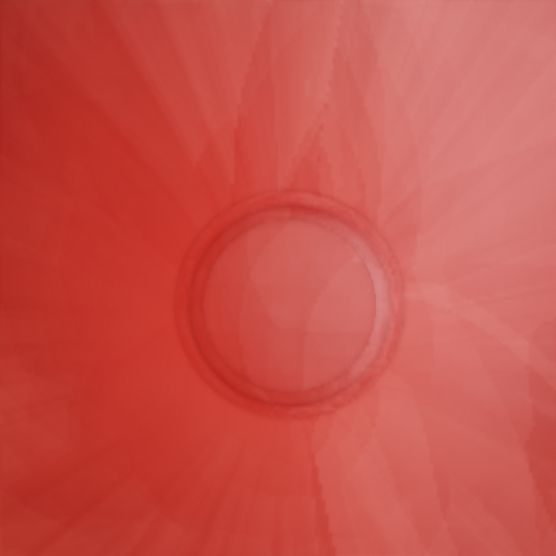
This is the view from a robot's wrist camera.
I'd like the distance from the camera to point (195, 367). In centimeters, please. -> 11.1 centimeters
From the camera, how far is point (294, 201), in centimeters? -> 12.1 centimeters
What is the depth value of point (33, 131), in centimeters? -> 6.0 centimeters
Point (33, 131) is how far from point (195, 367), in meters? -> 0.067 meters
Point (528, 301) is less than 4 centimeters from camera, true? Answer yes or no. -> no
